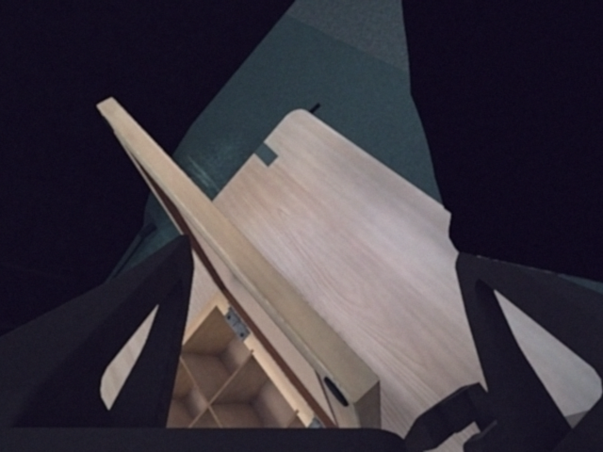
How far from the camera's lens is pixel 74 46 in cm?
125.4

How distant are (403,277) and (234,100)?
1.382 m

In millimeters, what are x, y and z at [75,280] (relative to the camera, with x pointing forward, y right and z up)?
(1515, -866, -208)

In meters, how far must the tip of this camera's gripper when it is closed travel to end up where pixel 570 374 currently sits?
0.304

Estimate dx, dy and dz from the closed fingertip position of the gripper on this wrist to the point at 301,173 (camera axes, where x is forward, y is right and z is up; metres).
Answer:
(0.390, -0.009, 0.076)

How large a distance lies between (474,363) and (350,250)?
0.165 metres

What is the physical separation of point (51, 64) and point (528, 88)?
4.915 feet

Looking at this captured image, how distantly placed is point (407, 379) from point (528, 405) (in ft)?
0.964

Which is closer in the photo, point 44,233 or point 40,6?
point 40,6

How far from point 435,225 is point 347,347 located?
317 mm

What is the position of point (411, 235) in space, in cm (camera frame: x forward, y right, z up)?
(42.4, 11.5, -1.0)

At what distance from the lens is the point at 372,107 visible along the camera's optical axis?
1.282 metres

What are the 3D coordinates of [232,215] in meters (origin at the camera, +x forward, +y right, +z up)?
(0.554, -0.096, 0.015)

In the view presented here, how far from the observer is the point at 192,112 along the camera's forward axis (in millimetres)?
1657

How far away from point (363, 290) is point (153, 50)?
51.83 inches

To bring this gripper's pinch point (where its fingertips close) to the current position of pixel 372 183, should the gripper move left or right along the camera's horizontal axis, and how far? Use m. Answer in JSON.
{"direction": "right", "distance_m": 0.075}

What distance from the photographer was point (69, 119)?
52.00 inches

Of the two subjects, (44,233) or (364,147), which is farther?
(44,233)

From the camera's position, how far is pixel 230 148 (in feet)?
5.024

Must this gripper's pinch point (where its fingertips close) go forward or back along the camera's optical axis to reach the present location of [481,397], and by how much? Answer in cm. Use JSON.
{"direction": "forward", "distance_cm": 15.7}

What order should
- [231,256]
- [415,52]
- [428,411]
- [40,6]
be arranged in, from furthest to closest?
[40,6] → [428,411] → [231,256] → [415,52]

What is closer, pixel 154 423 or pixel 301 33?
pixel 154 423

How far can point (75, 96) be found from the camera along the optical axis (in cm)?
129.3

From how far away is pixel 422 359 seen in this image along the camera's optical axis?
37.9 cm

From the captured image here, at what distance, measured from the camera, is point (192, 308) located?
53.1cm

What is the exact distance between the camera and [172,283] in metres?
0.110

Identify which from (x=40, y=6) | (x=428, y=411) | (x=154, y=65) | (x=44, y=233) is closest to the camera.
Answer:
(x=428, y=411)
